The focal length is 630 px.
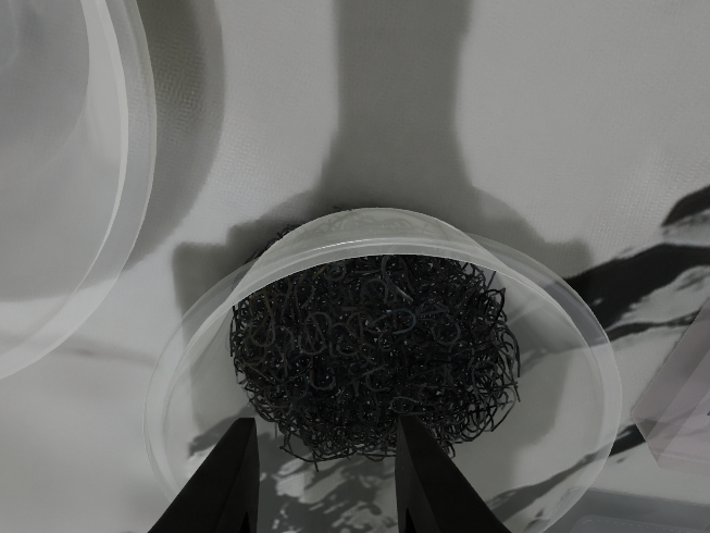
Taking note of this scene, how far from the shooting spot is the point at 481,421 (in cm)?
17.1

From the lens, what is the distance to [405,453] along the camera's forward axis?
0.097m

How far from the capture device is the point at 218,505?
0.077 m

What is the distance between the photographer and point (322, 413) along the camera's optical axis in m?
0.173

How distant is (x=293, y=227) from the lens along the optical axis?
148mm

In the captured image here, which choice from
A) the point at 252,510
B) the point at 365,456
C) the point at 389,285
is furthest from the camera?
the point at 365,456

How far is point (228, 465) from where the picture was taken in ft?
0.285

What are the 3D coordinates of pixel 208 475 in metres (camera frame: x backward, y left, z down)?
(-0.084, 0.020, 0.028)

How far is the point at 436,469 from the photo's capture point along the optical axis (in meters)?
0.086

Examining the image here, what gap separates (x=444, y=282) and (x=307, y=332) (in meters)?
0.035

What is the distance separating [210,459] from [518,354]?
0.302 ft

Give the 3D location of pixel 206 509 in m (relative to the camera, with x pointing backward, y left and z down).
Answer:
(-0.076, 0.018, 0.029)

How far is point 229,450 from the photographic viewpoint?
0.299 feet

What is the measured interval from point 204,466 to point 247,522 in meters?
0.016

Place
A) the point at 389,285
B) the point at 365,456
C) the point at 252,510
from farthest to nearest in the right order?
the point at 365,456, the point at 389,285, the point at 252,510

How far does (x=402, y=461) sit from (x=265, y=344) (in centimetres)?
6.2

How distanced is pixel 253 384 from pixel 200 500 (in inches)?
3.29

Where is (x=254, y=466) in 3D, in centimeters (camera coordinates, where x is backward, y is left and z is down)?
(-10.4, 1.7, 3.3)

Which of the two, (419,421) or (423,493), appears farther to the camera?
(419,421)

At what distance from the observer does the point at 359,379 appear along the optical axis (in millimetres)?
164

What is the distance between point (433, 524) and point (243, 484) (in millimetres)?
29

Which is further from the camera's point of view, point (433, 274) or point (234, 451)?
point (433, 274)

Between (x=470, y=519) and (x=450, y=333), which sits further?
(x=450, y=333)
